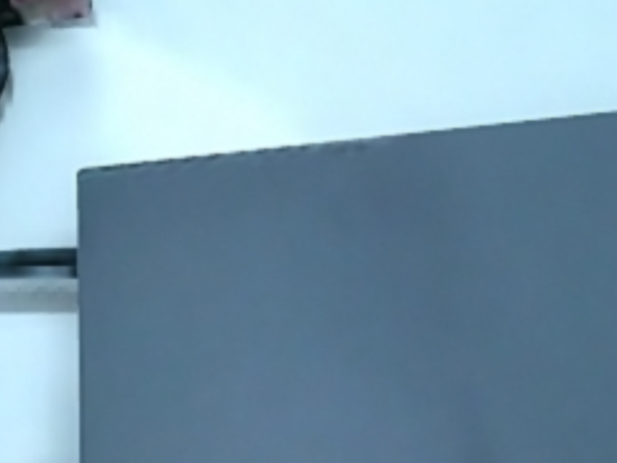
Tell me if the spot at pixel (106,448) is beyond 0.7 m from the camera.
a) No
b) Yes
a
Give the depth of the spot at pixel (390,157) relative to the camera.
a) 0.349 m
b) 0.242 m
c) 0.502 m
a
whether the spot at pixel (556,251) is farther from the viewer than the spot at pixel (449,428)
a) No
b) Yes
b
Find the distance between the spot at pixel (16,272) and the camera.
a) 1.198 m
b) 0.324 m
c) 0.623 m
b
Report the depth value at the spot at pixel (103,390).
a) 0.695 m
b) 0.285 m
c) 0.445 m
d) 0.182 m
b
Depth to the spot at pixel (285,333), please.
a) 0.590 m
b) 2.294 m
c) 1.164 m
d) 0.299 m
d
